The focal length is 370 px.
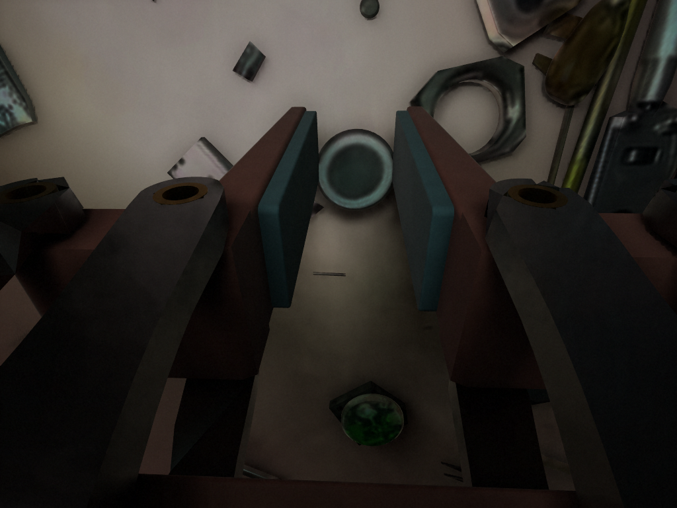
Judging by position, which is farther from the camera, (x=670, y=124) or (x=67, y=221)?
(x=670, y=124)

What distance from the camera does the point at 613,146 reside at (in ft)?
0.384

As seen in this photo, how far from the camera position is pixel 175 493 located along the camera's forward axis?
20mm

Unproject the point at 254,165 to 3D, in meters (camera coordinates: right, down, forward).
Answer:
(-0.014, -0.015, 0.064)

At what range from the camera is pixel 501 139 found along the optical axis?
118 mm

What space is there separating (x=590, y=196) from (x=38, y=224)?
14.7cm

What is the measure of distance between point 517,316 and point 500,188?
0.015m

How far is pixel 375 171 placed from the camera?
0.108 meters

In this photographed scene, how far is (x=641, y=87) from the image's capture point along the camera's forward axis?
0.111m

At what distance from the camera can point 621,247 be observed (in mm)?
32

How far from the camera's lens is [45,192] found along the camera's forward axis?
0.140ft

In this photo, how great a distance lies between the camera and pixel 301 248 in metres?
0.076

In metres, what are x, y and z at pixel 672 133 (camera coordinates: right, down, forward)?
(0.103, -0.037, 0.114)

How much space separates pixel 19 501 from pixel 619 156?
0.150 meters

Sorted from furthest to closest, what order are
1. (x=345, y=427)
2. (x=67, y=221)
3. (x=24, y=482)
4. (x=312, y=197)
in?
(x=345, y=427)
(x=312, y=197)
(x=67, y=221)
(x=24, y=482)

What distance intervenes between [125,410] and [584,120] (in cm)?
14.4

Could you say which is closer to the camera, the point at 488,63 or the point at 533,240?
the point at 533,240
